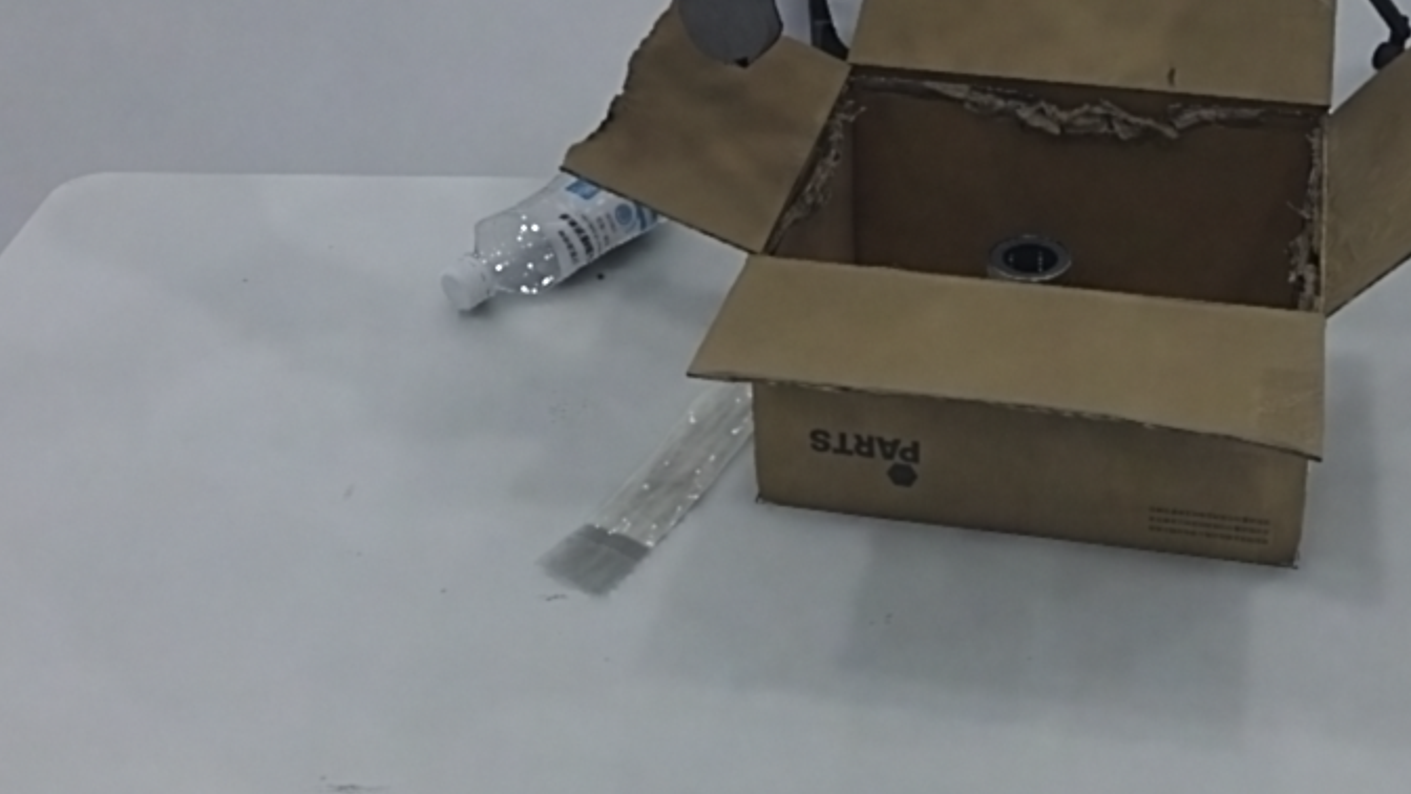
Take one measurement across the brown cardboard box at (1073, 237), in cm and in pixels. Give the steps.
True size ≈ 42.5 cm
Edges: (575, 178), (1385, 275)
Size in pixels = √((1385 − 575)² + (275 − 178)²) = 816 px
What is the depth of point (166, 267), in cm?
134.4
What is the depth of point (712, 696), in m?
1.002
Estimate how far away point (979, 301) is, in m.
1.019
